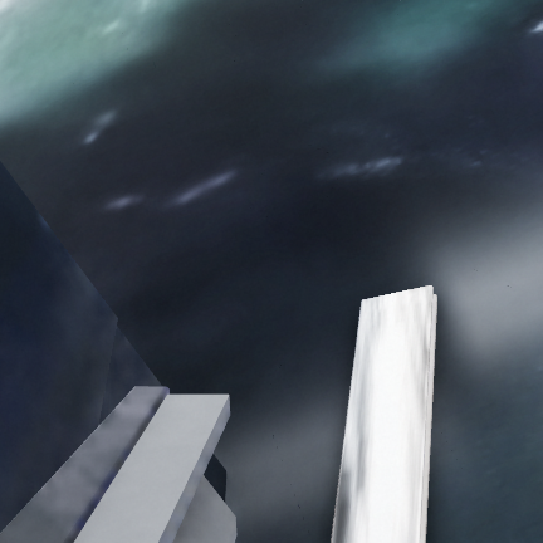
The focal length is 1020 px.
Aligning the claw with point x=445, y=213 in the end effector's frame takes 0.7 cm to the right and 2.6 cm down.
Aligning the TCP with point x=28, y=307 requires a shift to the left.
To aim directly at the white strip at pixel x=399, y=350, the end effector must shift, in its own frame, down.
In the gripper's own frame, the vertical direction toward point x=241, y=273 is down.
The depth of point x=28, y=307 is 23.9 cm.
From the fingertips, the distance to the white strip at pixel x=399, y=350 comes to 20.7 cm.
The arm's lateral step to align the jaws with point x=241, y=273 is 7.4 cm to the left.
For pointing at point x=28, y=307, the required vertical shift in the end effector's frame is down.
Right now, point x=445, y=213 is 26.9 cm from the gripper tips.
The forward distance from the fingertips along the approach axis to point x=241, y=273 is 27.6 cm.
